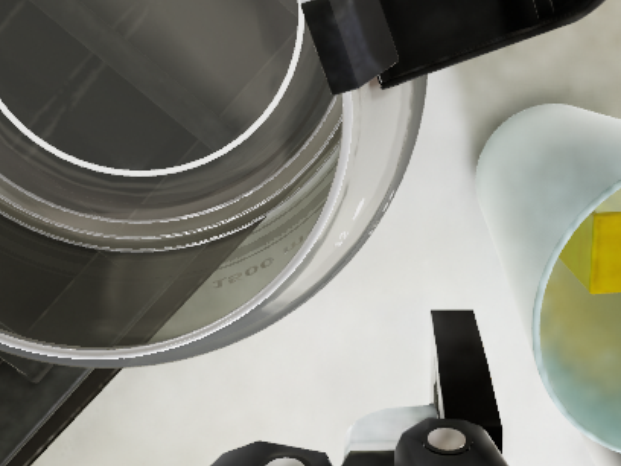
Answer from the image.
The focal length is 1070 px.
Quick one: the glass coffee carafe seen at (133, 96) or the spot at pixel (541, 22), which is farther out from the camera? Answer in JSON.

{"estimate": "glass coffee carafe seen at (133, 96)"}

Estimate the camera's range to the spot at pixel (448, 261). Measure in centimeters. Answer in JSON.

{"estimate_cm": 40.8}

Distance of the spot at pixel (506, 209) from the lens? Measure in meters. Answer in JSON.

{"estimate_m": 0.330}

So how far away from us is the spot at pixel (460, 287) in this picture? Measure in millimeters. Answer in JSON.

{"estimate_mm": 412}

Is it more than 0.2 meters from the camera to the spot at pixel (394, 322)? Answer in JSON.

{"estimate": true}

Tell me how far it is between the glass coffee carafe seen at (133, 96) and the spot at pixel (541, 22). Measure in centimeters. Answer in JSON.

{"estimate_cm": 16.2}

